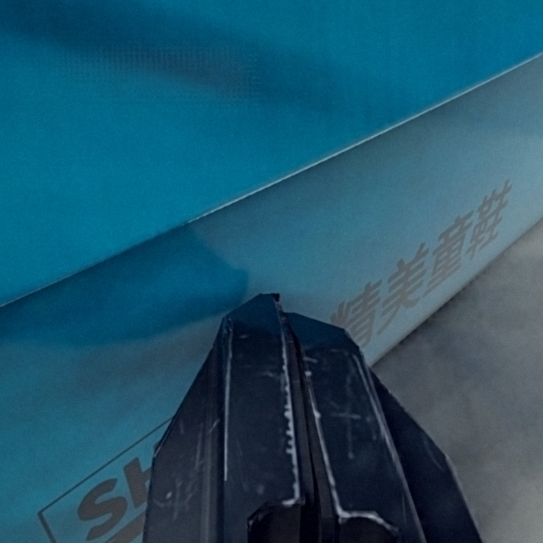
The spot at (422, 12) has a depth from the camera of 9.4 cm.
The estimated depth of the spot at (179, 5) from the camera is 6.7 cm.
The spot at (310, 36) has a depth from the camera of 8.1 cm.
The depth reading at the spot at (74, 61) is 6.2 cm.
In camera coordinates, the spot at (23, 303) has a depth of 7.6 cm.
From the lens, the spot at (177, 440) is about 7.1 cm away.
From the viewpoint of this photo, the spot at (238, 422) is 6.4 cm away.
